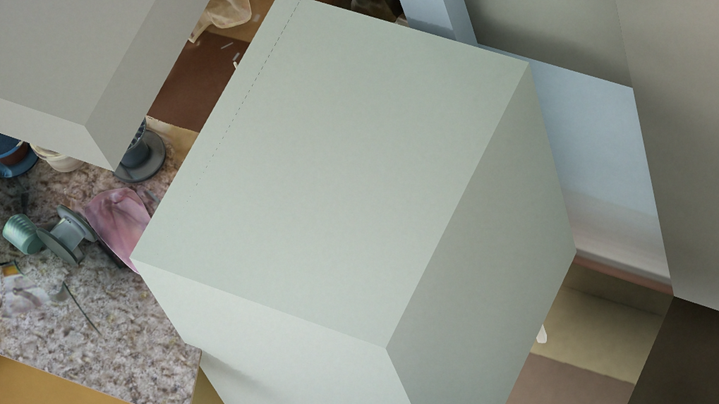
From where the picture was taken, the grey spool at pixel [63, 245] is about 436 cm away.
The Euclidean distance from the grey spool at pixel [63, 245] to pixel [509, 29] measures 104 cm.
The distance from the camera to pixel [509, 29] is 414 cm.
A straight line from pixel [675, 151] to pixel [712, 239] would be 37 cm long.
